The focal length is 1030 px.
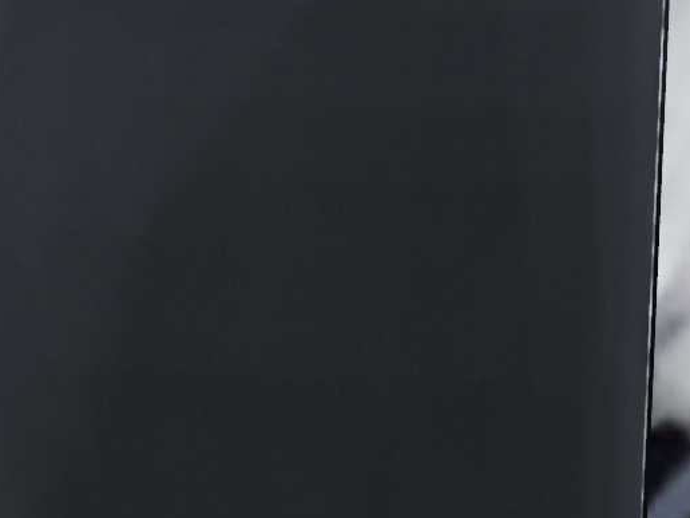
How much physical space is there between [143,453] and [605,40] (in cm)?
2.8

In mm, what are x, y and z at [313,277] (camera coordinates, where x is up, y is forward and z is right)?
(-1, 46, -1)

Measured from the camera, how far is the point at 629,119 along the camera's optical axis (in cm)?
4.6

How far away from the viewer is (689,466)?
0.220m

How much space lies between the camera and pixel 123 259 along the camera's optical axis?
0.045m

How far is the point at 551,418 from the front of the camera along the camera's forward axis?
0.152 feet

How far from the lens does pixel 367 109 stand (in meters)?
0.046

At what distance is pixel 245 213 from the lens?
0.046 metres

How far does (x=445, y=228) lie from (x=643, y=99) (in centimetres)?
1.1

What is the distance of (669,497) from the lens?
0.721 feet

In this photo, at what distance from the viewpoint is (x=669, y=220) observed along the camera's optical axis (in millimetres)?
218

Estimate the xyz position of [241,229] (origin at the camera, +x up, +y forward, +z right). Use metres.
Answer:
(0.001, 0.046, -0.005)

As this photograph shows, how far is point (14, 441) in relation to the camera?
0.045m

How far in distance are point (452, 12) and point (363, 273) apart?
12 millimetres

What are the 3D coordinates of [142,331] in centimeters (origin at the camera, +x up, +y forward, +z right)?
(-0.3, 4.5, -0.9)

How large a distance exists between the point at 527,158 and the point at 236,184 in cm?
1.3
